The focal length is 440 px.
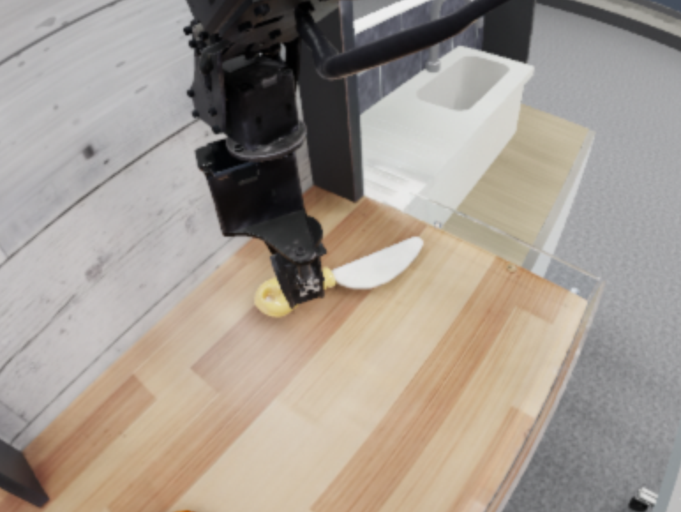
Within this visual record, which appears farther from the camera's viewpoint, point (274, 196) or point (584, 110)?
point (584, 110)

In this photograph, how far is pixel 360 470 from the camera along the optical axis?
0.223 m

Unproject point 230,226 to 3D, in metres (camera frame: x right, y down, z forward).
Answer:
(-0.057, -0.015, 0.224)

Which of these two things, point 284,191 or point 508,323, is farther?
point 508,323

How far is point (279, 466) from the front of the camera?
22.7cm

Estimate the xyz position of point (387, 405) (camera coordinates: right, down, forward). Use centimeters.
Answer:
(2.8, 8.8, 24.9)

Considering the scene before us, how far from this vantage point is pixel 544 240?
18.92 inches

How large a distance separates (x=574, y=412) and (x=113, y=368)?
34.32 inches

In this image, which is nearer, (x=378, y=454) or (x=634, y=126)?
(x=378, y=454)

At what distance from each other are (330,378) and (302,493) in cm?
7.3

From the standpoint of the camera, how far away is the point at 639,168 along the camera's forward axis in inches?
51.83

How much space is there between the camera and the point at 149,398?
10.18 inches

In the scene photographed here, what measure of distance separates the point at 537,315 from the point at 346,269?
0.138 meters

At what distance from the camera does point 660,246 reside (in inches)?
42.26

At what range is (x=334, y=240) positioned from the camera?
0.341m

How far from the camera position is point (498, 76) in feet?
1.858

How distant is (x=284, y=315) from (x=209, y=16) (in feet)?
0.689
